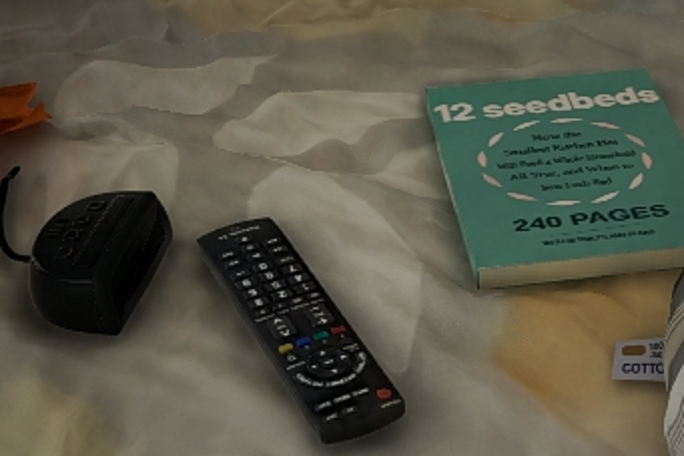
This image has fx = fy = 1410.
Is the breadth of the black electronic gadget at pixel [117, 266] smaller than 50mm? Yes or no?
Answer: no
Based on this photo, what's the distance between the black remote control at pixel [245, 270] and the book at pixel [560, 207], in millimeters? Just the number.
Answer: 207
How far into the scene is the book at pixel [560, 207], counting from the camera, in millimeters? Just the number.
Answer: 920
